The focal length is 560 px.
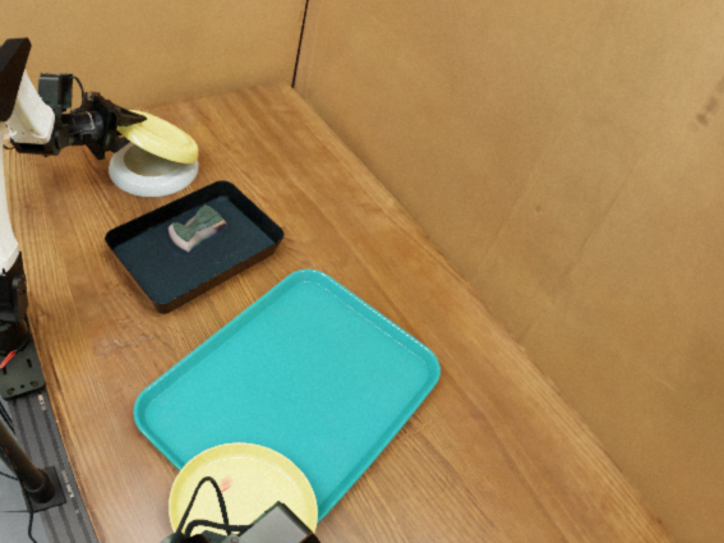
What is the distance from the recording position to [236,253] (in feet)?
3.103

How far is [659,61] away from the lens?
1.972 feet

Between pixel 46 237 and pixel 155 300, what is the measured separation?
25.7 cm

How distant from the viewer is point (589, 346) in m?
0.842

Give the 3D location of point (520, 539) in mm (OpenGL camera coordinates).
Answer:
(234, -386, -731)

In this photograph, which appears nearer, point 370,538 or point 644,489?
point 370,538

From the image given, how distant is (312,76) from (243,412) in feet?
2.730

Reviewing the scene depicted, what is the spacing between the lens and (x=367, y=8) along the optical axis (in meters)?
1.025

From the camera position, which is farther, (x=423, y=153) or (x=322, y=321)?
(x=423, y=153)

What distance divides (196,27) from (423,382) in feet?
2.881

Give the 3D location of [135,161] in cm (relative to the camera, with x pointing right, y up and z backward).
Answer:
(-44.3, 21.4, -102.6)

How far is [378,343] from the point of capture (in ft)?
2.963

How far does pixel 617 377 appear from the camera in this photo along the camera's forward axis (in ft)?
2.654

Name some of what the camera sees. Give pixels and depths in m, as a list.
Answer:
- teal tray (313, 351): 0.864 m
- black tray (234, 249): 0.950 m
- sponge (197, 224): 0.950 m

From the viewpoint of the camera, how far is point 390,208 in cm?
112.9

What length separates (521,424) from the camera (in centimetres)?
86.1

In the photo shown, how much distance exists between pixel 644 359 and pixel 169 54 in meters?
1.104

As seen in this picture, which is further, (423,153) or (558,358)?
(423,153)
